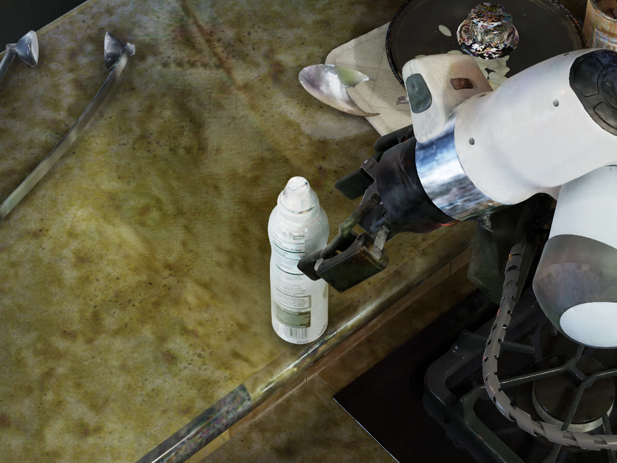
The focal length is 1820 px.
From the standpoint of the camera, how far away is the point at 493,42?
5.823 feet

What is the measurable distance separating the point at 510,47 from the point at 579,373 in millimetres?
325

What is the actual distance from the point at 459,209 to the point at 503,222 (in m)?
0.059

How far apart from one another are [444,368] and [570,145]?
55.9 centimetres

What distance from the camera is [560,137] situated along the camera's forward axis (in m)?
1.281

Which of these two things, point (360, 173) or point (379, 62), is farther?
point (379, 62)

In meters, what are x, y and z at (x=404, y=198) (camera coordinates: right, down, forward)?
(0.074, -0.025, 1.411)

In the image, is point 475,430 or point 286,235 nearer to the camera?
point 286,235

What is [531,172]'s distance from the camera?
131.5 cm

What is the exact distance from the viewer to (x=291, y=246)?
153.2 centimetres

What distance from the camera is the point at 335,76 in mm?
1830

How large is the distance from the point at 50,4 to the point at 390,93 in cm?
122.4

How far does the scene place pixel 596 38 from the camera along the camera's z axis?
6.047 ft

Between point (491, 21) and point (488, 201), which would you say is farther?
point (491, 21)

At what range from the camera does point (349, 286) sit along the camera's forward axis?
145.4cm

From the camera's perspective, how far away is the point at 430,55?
1.402 m

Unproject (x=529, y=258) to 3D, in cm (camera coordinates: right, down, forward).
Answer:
(17.5, 2.2, 143.9)
